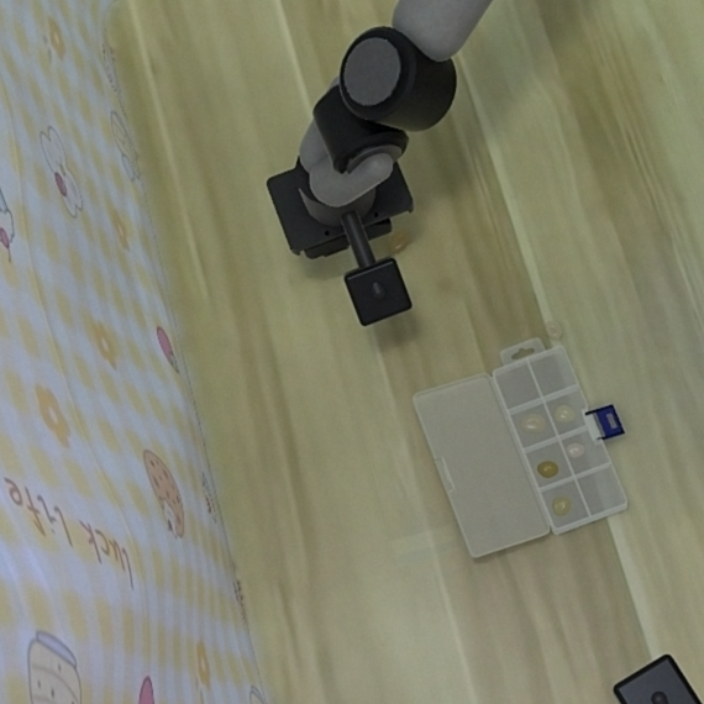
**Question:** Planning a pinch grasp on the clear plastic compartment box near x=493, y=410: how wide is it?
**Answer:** About 0.15 meters.

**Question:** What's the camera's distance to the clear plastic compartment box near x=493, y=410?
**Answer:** About 1.26 meters.

